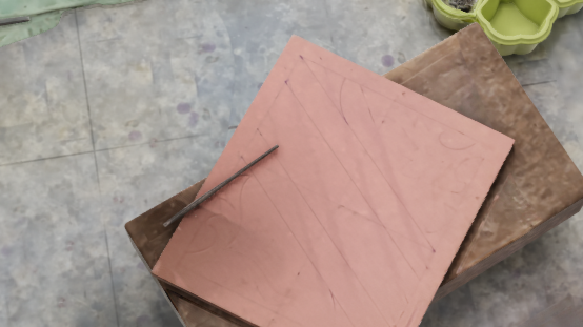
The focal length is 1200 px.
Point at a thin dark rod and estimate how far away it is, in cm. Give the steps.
Location: (220, 186)
Edges: (163, 225), (278, 146)
Apparent size = sqrt((278 - 163)^2 + (225 - 146)^2) = 140 px
True size ≈ 15.1 cm
Depth = focal length * true size / apparent size = 1200 * 15.1 / 140 = 129.4 cm
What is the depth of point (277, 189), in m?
1.289
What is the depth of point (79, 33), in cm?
149.0
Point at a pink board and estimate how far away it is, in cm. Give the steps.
Location: (389, 220)
Edges: (223, 150), (449, 268)
Apparent size = sqrt((449 - 223)^2 + (268 - 150)^2) = 255 px
True size ≈ 27.5 cm
Depth = focal length * true size / apparent size = 1200 * 27.5 / 255 = 129.4 cm
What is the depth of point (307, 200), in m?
1.287
